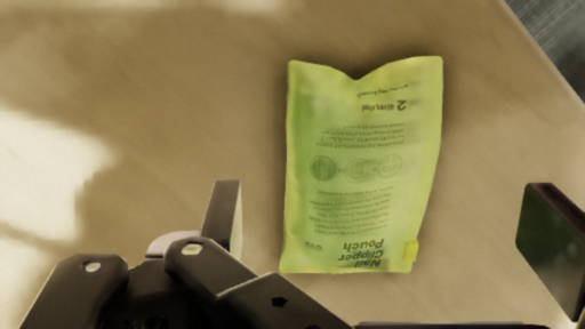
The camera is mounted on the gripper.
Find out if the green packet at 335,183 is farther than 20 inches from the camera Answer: Nope.
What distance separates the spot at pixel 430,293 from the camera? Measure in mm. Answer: ~260 millimeters.
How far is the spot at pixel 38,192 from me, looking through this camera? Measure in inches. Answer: ~9.3 inches.
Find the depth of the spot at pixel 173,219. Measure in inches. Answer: ~9.5 inches.
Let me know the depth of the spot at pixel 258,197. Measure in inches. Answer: ~9.4 inches.
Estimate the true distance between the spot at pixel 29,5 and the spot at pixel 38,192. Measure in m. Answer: ~0.079 meters.
